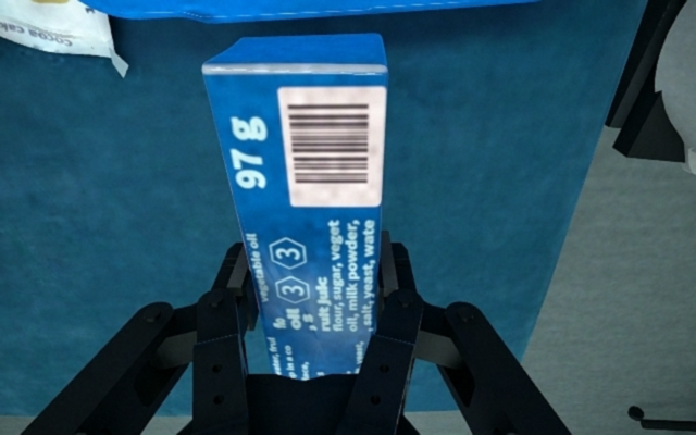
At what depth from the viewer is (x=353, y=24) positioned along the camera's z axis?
0.852 feet

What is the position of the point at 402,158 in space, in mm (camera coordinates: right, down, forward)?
(44, -47, 312)

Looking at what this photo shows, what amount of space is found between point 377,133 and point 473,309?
6.4 cm

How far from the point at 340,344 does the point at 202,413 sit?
7.5cm

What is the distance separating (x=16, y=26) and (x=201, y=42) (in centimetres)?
11.0

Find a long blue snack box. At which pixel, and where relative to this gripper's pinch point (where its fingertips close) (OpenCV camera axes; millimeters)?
(302, 201), offset (-2, -20, -46)

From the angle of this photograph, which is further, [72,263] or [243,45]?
[72,263]

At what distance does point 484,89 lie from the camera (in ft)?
0.927

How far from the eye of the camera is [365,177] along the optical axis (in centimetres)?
11.6

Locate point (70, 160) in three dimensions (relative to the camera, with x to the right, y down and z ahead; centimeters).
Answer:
(-22.3, -4.6, 31.4)

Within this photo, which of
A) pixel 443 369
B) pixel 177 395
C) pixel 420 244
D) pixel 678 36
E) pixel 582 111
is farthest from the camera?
pixel 177 395

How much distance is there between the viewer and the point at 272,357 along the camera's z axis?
168 mm

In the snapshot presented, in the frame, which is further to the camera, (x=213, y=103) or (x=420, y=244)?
(x=420, y=244)

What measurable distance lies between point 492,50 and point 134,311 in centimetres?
41.0

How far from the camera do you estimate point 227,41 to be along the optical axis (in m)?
0.266

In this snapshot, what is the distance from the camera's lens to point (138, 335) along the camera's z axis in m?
0.116

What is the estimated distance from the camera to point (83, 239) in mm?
357

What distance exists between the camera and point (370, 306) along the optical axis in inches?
5.78
